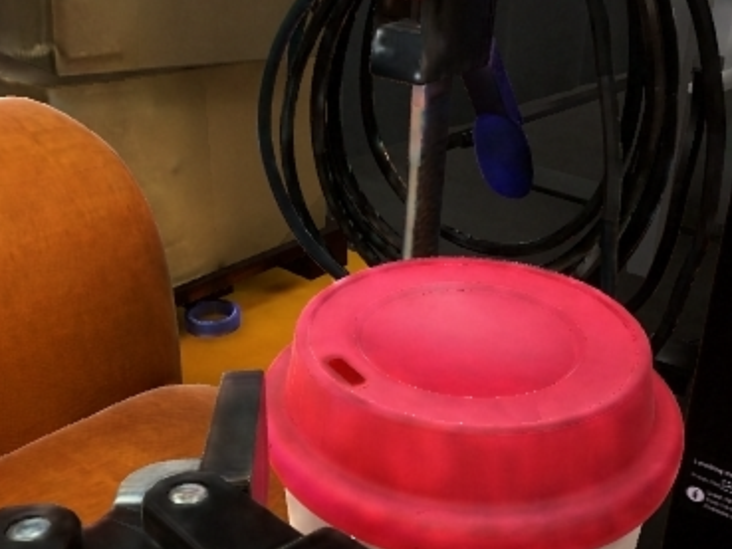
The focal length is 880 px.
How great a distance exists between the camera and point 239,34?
49.07 inches

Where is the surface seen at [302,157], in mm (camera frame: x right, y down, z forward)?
(-112, -205, 1542)

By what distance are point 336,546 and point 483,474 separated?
80 mm

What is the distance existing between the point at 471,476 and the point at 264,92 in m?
0.21

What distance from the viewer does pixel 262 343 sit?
4.713ft

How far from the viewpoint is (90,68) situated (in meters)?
1.10

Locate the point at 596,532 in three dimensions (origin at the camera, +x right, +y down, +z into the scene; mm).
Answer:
(43, 49, 170)

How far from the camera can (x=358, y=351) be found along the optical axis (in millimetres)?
193

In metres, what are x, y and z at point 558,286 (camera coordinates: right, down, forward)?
(0.048, 0.003, 0.222)

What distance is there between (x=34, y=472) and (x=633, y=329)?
1.112 ft

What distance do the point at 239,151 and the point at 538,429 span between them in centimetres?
130.6

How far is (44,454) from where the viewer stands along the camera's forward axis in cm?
45.2

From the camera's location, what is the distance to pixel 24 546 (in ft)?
0.33

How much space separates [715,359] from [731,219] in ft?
0.20

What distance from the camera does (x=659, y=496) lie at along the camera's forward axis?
0.18 metres

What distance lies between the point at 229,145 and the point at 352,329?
4.092 feet

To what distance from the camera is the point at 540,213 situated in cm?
196.5

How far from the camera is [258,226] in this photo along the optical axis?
152.2cm
